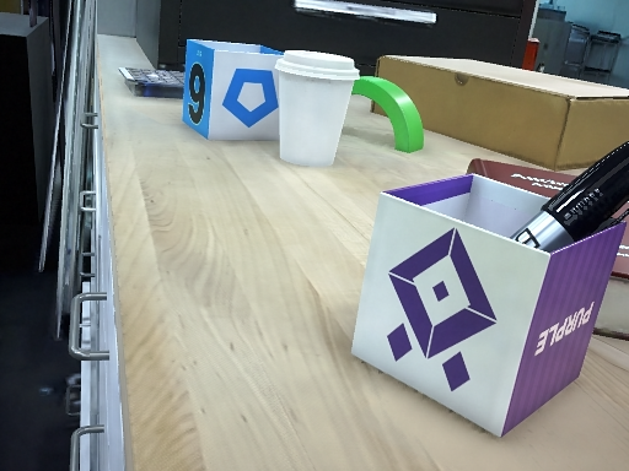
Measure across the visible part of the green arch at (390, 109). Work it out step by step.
Actual span ≈ 11.0 cm
Edges: (364, 76), (422, 149)
Span in the image = √((422 − 364)² + (149 − 76)²) = 93 px
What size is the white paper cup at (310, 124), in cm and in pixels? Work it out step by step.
Actual span ≈ 8.6 cm
Edges: (305, 165), (316, 77)
Span in the image = √((316 − 305)² + (165 − 77)²) = 89 px
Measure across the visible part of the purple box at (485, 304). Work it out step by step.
Actual span ≈ 11.0 cm
Edges: (366, 267), (590, 338)
Span in the image = √((590 − 366)² + (338 − 267)²) = 235 px
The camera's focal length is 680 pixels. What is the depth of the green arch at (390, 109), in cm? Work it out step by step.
Depth = focal length × actual span ÷ span in the image = 680 × 11.0 ÷ 93 = 80.4 cm
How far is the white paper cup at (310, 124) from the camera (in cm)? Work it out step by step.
Depth = focal length × actual span ÷ span in the image = 680 × 8.6 ÷ 89 = 65.7 cm
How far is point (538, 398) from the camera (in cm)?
29.4
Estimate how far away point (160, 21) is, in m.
1.086
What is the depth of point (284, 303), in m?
0.369
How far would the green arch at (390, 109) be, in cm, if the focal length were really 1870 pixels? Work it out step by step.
Depth = focal length × actual span ÷ span in the image = 1870 × 11.0 ÷ 93 = 221.2 cm
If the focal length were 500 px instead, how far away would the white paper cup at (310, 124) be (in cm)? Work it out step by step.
Depth = focal length × actual span ÷ span in the image = 500 × 8.6 ÷ 89 = 48.3 cm
